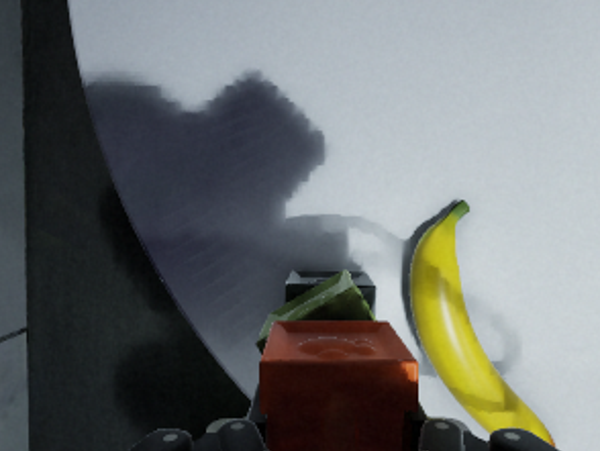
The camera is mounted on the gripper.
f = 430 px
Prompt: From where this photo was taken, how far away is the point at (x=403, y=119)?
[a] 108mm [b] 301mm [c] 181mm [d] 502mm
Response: b

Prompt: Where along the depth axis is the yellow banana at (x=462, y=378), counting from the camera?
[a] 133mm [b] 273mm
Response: b

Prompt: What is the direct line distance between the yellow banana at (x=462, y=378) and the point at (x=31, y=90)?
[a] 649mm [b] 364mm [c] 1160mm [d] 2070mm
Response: c

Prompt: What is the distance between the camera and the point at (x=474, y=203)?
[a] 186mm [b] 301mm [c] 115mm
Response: b

